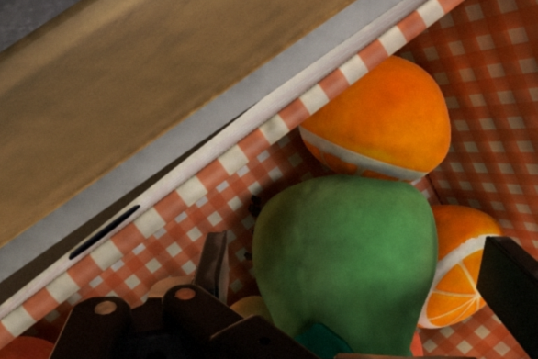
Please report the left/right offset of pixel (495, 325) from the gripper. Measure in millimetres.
Something like 75 millimetres right.
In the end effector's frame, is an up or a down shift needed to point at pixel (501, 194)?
You'd move up.
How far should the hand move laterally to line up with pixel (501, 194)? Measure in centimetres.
Should be 6.6 centimetres right.
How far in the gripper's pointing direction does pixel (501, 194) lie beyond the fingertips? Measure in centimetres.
Around 2.6 centimetres forward.
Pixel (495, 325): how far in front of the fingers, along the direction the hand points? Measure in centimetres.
2.5 centimetres forward.
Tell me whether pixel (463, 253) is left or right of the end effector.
Right for pixel (463, 253).
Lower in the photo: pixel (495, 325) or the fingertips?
Pixel (495, 325) is lower in the photo.
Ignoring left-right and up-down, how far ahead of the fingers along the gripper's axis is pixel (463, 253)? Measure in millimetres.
Approximately 10 millimetres.
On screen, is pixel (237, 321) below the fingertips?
Yes.
